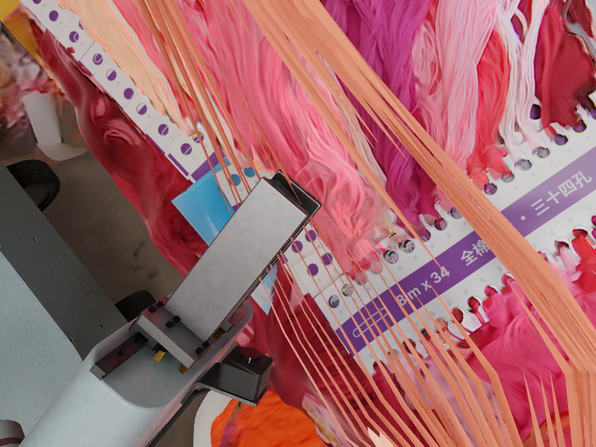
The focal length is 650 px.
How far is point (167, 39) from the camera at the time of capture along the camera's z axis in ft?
1.04

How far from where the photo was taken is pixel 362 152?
0.45 metres

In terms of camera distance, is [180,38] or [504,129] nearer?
[180,38]

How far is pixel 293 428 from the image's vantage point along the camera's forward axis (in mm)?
1016

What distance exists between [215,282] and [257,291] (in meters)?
0.19

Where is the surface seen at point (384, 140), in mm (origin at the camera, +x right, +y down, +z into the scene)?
(58, -56, 438)

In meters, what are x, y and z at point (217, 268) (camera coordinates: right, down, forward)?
(-0.041, 0.023, 0.334)

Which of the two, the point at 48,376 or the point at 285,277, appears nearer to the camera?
the point at 285,277

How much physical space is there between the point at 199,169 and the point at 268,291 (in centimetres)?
11.1

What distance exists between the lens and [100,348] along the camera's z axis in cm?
31.3

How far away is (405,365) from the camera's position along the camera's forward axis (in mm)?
456

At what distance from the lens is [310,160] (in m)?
0.45

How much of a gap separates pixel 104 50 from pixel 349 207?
250mm

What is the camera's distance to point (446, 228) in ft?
1.47

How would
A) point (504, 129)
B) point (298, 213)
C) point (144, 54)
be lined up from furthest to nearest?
point (144, 54) → point (504, 129) → point (298, 213)

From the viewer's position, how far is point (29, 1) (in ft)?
1.82

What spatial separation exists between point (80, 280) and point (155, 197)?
0.51 meters
